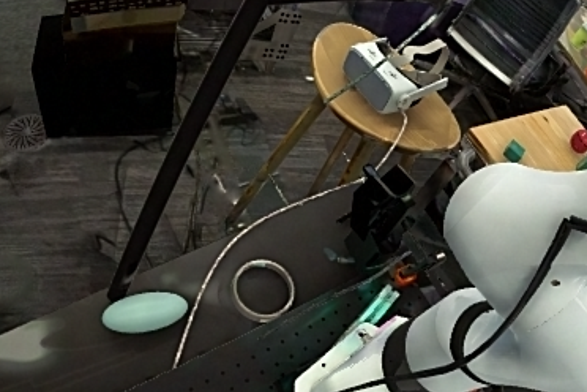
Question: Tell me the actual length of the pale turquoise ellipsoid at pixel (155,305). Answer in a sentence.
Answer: At its longest, the pale turquoise ellipsoid at pixel (155,305) measures roughly 12.1 centimeters.

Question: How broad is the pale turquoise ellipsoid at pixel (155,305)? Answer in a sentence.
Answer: The breadth of the pale turquoise ellipsoid at pixel (155,305) is about 5.3 centimeters.

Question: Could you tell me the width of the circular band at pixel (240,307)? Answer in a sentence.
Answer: From the image, the width of the circular band at pixel (240,307) is estimated at 9.8 centimeters.

